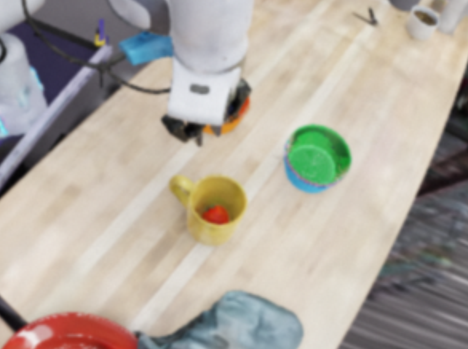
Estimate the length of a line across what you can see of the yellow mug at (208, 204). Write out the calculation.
Physical size ≈ 9.5 cm
Opposite edges: (187, 215), (244, 188)
Apparent size = √((244 - 187)² + (215 - 188)²) = 63 px
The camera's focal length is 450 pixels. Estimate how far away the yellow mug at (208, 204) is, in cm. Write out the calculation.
Depth = focal length × physical size / apparent size = 450 × 9.5 / 63 = 67.9 cm
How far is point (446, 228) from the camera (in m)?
1.86
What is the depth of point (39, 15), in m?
2.30
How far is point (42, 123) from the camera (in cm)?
101.3
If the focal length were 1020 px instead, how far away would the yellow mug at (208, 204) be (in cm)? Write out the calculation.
Depth = focal length × physical size / apparent size = 1020 × 9.5 / 63 = 153.8 cm
